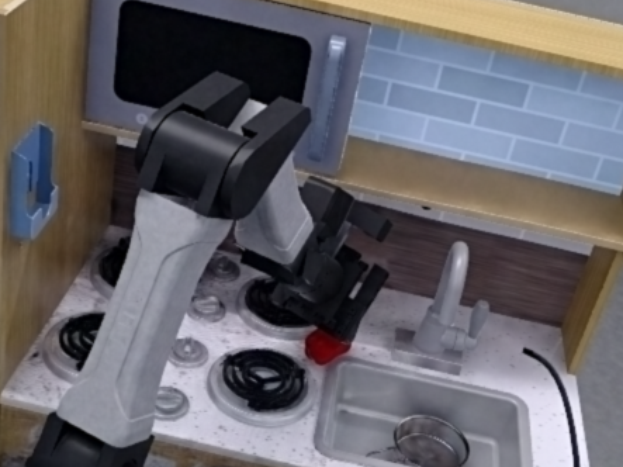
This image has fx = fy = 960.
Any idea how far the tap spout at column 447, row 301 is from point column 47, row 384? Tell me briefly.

Around 18.7 inches, point to point.

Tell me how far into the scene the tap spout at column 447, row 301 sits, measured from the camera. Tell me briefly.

Depth: 44.7 inches.

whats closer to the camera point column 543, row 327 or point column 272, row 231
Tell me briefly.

Point column 272, row 231 is nearer.

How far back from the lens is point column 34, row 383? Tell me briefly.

Point column 34, row 383 sits about 43.8 inches away.

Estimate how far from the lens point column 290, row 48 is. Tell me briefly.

About 42.4 inches.

